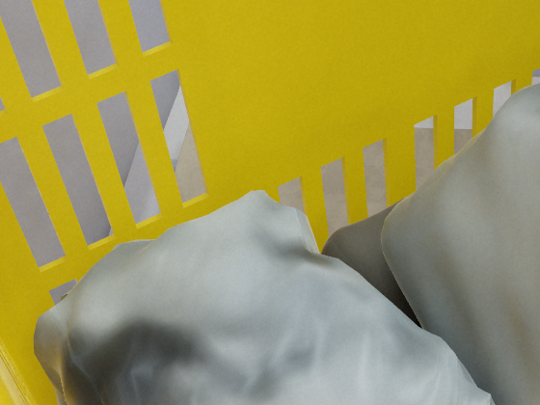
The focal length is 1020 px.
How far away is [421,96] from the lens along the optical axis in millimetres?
317

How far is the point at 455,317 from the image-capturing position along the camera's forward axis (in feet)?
0.79

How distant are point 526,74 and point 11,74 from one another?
0.17 metres

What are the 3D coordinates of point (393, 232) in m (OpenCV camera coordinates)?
(0.029, 0.008, 0.251)

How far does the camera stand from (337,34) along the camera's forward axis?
28.7 cm

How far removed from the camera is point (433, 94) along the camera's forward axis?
319mm

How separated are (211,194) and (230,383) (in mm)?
89

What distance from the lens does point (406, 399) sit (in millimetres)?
212

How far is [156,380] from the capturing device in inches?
8.44

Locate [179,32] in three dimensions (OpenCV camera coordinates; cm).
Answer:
(-2.3, -4.3, 26.0)

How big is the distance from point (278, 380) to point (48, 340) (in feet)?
0.20

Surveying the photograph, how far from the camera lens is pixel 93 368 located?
222 mm

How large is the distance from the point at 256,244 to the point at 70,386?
2.19 inches

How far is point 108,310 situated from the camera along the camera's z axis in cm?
23.0
